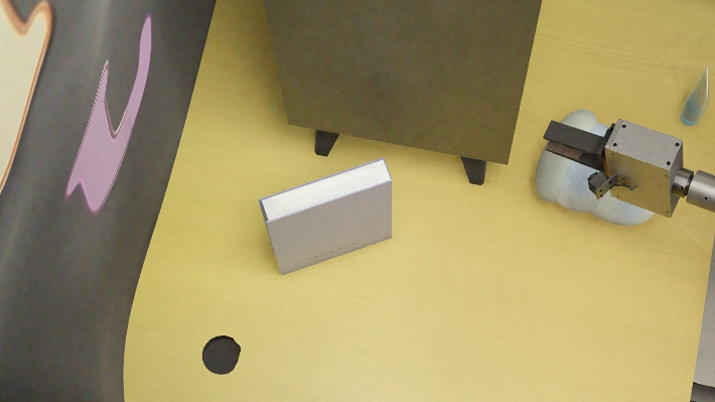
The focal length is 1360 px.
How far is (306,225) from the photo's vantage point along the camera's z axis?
1.797m

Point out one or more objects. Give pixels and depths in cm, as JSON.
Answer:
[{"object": "lavender book", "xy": [366, 214], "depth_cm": 183.9}, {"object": "blue white cream tube", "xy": [699, 102], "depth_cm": 194.0}]

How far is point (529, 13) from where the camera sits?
1461 millimetres

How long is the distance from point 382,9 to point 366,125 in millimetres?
356

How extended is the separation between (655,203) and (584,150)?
116mm

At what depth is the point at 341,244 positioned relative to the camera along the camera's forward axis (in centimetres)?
192.9

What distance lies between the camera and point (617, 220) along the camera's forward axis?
76.13 inches

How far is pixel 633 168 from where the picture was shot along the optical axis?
65.52 inches

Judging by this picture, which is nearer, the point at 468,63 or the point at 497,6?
the point at 497,6

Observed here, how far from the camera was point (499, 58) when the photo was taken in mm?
1580

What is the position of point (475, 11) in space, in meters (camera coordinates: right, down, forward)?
(0.129, -0.206, 1.482)

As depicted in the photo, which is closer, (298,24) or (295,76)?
(298,24)

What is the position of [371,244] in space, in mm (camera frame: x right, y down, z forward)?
(20, 63, 1978)

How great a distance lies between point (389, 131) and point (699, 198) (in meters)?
0.436

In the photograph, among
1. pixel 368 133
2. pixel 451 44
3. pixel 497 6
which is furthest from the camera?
pixel 368 133

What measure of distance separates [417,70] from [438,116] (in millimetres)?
136

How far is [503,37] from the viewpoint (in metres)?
1.527

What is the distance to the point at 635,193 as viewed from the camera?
1733mm
